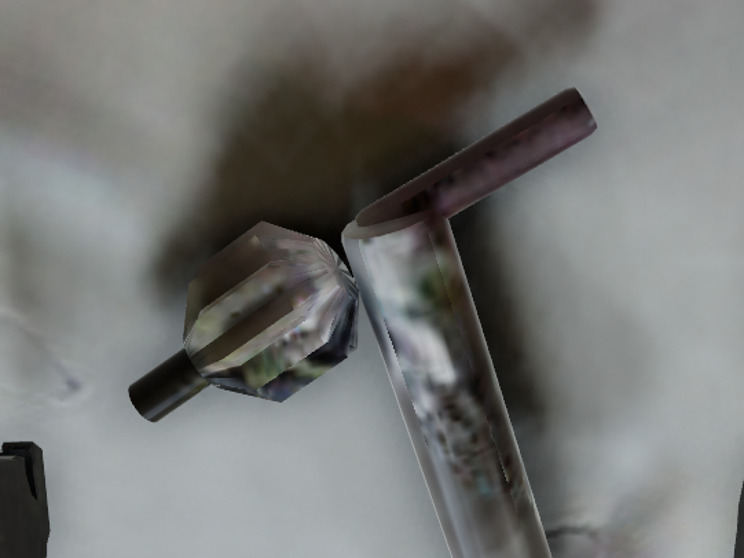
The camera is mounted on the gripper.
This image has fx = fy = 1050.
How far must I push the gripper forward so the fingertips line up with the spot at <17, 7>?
0.7 cm
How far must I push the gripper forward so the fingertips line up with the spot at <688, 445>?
0.8 cm
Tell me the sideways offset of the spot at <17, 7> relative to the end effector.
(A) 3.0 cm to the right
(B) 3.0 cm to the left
(B) 3.0 cm to the left
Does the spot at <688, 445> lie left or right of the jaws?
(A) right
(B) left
(A) right
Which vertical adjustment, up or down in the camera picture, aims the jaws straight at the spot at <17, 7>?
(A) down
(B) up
(B) up
